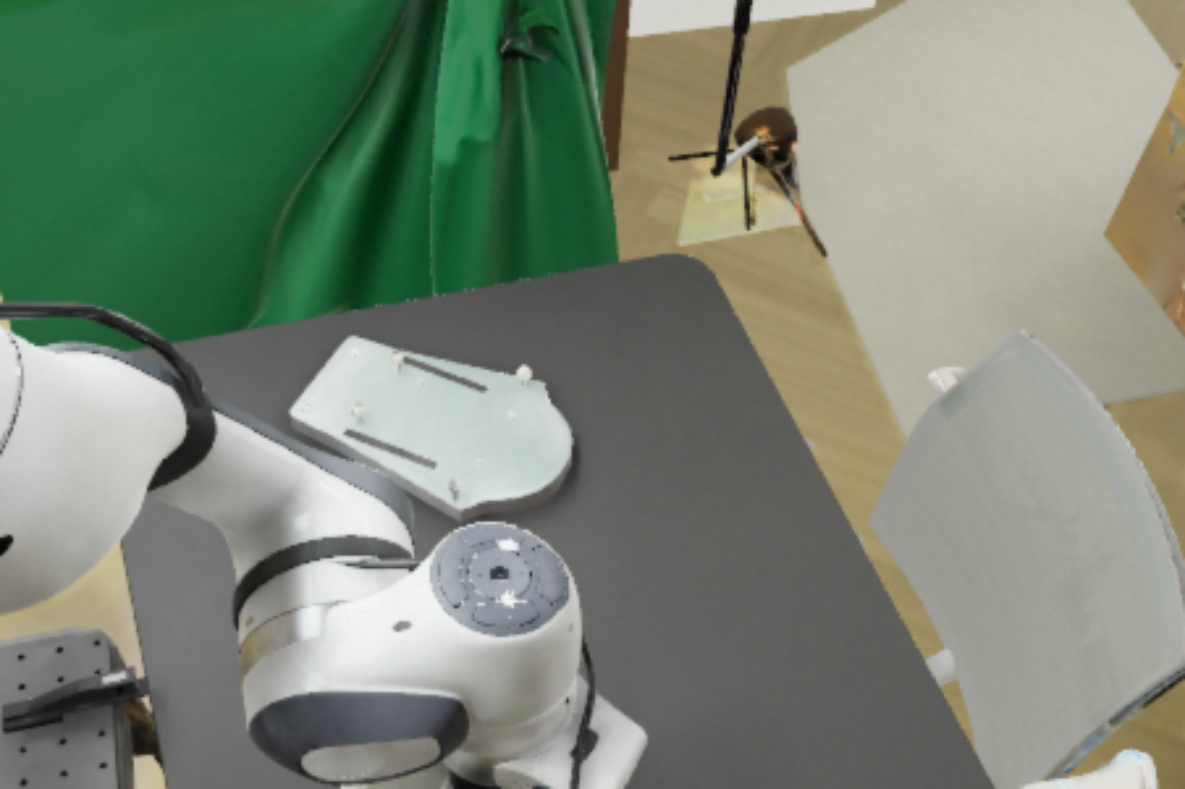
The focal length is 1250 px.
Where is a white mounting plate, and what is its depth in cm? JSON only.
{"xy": [515, 452], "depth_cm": 127.2}
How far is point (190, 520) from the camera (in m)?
1.199
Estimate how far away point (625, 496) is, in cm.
128.7
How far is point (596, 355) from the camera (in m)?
1.391
